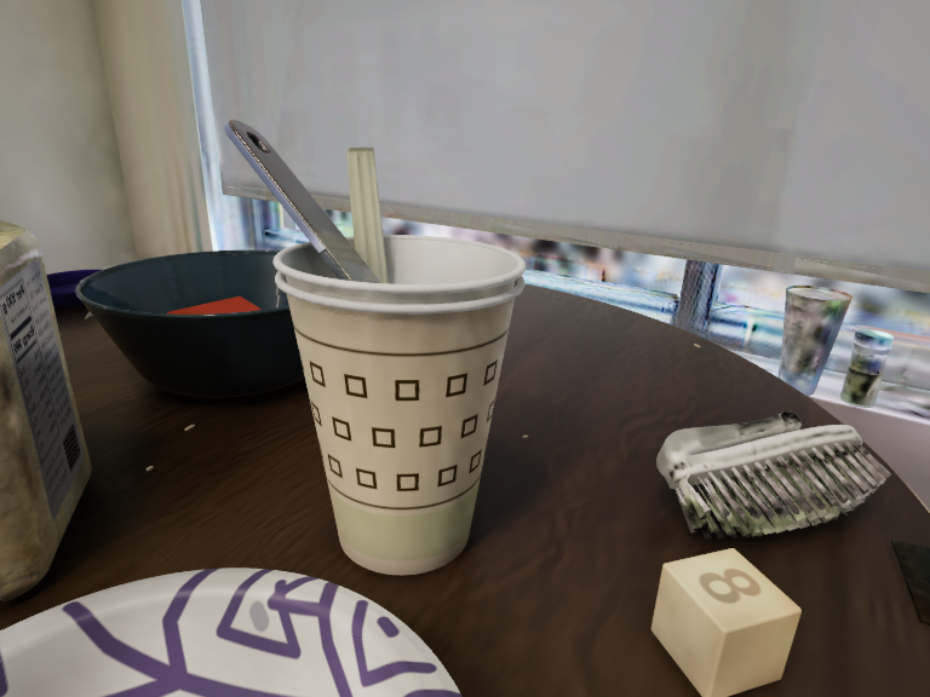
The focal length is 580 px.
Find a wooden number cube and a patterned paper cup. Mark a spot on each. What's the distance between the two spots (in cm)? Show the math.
Wooden number cube: pixel (699, 608), depth ~ 17.9 cm
Patterned paper cup: pixel (399, 491), depth ~ 20.7 cm
Offset in the image plane ~ 10.0 cm
Depth offset = 20.7 - 17.9 = 2.8 cm
Distance = sqrt(offset in the image plane**2 + depth offset**2) = sqrt(10.0**2 + 2.8**2) = 10.4 cm
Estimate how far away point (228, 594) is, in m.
0.17
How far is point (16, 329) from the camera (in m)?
0.21
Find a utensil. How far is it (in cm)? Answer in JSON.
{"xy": [363, 173], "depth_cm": 23.5}
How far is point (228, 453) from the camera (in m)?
0.31
